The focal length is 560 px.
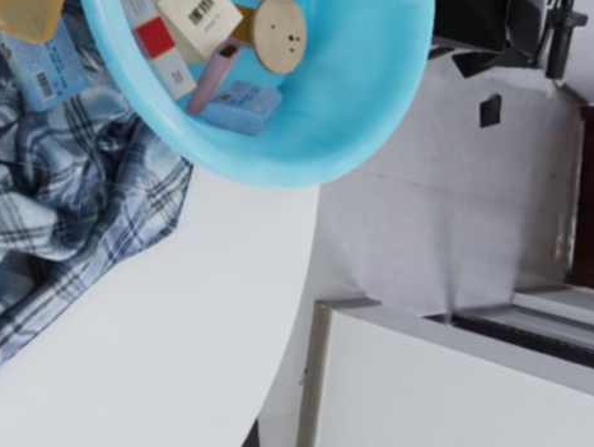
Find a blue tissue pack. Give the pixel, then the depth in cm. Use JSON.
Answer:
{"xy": [262, 105], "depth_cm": 42.7}

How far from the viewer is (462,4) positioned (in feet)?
4.74

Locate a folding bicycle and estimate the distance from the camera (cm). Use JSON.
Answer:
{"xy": [515, 15], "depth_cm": 129.5}

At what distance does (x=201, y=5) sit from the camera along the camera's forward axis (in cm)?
40.2

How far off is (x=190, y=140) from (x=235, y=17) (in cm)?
14.9

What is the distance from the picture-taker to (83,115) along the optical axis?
406 mm

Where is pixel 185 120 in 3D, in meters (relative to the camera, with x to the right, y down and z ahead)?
(-0.068, -0.063, 0.327)

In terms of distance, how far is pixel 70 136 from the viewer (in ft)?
1.29

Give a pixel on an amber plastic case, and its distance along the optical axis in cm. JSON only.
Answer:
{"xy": [22, 10], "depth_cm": 32.1}

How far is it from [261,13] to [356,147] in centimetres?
13.9

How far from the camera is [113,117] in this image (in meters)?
0.42

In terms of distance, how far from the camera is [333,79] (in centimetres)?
49.2

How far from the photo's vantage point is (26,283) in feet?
1.23

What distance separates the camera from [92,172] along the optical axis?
1.272ft

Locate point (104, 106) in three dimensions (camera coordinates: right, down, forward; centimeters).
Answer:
(-15.0, -9.1, 41.8)
